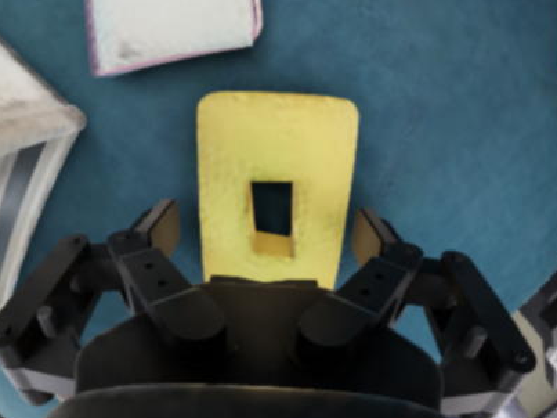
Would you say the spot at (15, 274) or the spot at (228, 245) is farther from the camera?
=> The spot at (15, 274).
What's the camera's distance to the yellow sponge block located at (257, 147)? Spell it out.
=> Thirteen centimetres.
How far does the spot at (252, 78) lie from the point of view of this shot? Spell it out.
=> Fourteen centimetres.
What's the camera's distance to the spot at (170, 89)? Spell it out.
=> Fourteen centimetres.
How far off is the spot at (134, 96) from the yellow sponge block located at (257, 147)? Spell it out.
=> Seven centimetres.
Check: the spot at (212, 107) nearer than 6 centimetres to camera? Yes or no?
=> No.
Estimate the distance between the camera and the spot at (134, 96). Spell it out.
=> Fourteen centimetres.
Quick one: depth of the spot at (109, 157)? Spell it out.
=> Sixteen centimetres.
